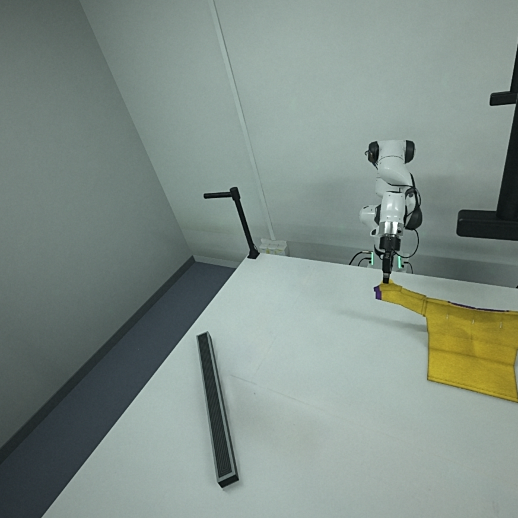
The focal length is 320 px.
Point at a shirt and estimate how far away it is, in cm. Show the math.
Pixel: (459, 345)
Edges: (456, 387), (471, 306)
Apparent span = sqrt((471 - 456)**2 + (387 - 306)**2) = 82 px
Physical span ~ 28.6 cm
Distance = focal length * physical span / apparent span = 320 * 28.6 / 82 = 111.6 cm
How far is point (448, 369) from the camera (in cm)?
115.5
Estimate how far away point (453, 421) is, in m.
1.020
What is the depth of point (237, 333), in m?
1.525
